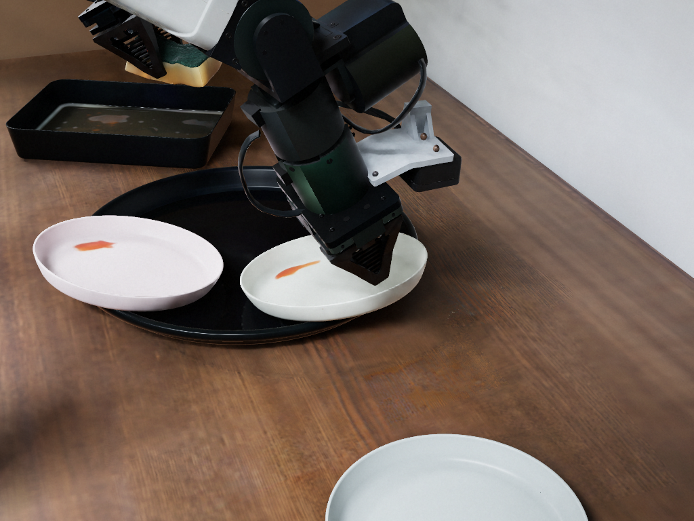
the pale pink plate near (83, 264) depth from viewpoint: 97.5 centimetres.
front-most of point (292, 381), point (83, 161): Point (292, 381).
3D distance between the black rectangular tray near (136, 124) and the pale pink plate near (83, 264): 41.1 centimetres.
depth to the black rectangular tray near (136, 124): 133.9 centimetres.
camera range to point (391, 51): 69.6 centimetres.
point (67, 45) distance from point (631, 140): 96.9 centimetres.
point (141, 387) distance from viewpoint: 85.3 centimetres.
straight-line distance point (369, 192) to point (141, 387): 27.3 centimetres.
